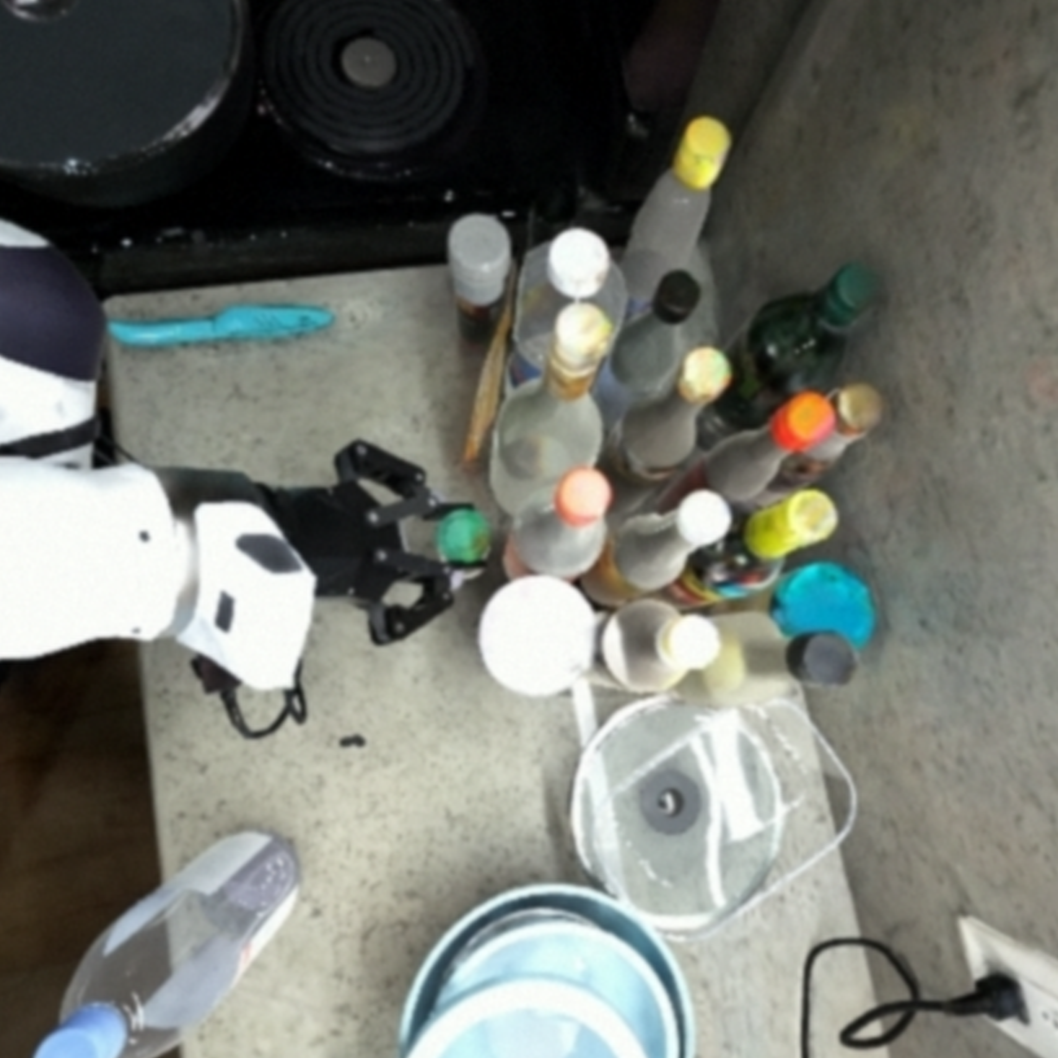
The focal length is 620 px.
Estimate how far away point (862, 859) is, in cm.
55.8
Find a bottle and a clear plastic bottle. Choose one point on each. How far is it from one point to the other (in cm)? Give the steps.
Bottle: at (636, 455), depth ≈ 46.0 cm
Clear plastic bottle: at (242, 885), depth ≈ 42.5 cm
Gap in the image plane ≈ 40.7 cm
Depth gap = 46.0 - 42.5 = 3.5 cm
Straight-line distance = sqrt(gap in the image plane^2 + depth gap^2) = sqrt(40.7^2 + 3.5^2) = 40.9 cm
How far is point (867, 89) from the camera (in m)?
0.397
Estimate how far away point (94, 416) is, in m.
0.331
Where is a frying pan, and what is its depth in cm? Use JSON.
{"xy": [185, 172], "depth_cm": 51.1}
